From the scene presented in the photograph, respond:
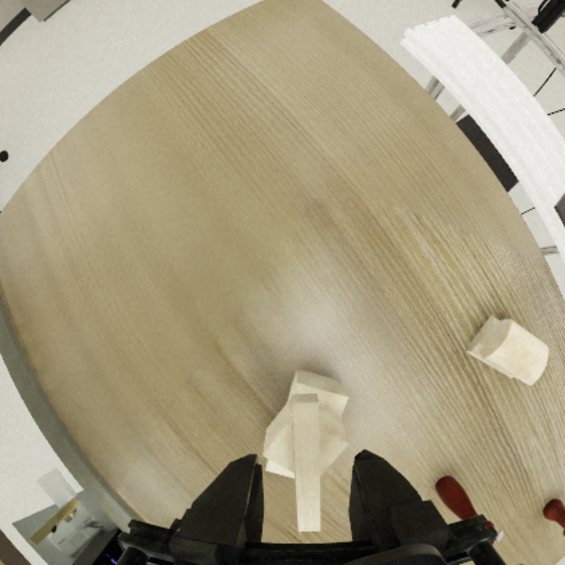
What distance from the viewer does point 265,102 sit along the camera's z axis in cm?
18.5

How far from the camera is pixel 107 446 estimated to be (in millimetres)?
189

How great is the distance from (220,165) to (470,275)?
0.185 metres

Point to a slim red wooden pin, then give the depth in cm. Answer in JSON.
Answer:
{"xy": [459, 506], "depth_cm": 13.8}

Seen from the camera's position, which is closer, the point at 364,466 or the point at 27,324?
the point at 364,466

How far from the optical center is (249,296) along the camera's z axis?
0.184 metres

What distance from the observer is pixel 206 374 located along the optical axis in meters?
0.185

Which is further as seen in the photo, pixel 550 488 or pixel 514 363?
pixel 550 488

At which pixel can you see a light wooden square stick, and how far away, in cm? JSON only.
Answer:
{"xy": [300, 402], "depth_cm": 10.4}

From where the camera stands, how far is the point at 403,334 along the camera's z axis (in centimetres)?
17.9

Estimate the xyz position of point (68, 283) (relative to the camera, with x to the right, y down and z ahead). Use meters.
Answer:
(-0.165, 0.003, 0.191)

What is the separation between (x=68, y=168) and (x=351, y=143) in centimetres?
22.5

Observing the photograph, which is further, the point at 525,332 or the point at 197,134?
the point at 197,134

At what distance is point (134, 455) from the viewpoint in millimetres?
187

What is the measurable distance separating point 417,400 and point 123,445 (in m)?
0.218

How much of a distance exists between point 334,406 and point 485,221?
0.162 metres

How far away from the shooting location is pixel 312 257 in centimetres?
18.2

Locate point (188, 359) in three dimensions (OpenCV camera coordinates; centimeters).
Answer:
(-6.2, 5.0, 18.6)

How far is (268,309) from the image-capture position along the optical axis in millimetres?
183

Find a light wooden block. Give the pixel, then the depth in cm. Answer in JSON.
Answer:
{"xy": [502, 338], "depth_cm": 14.9}
